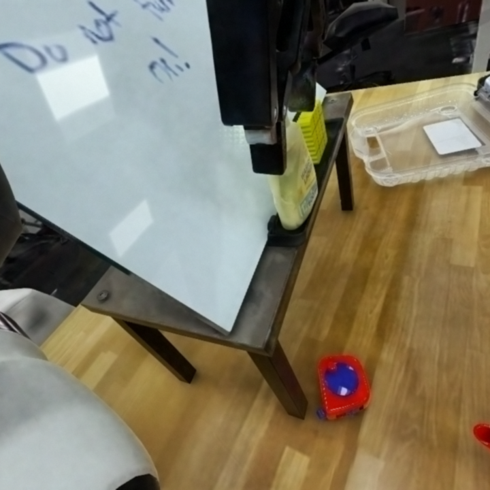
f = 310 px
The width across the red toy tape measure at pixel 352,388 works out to 49 mm.
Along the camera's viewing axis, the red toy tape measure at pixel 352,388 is 320 mm out.
